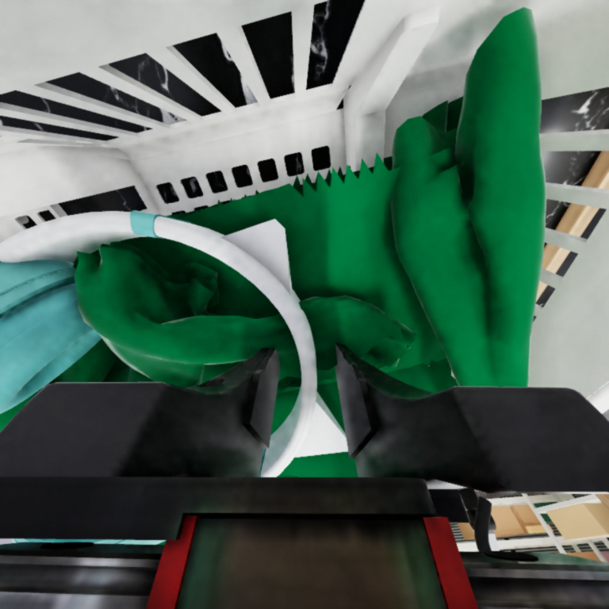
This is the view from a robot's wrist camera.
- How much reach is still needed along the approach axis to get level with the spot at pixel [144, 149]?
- Estimated 9.3 centimeters.
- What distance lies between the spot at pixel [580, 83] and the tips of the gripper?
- About 16.7 centimeters from the spot at pixel [580, 83].
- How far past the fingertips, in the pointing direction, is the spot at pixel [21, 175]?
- 4.5 centimeters forward.
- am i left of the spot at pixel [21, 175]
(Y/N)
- N
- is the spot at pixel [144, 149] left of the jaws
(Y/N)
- Y
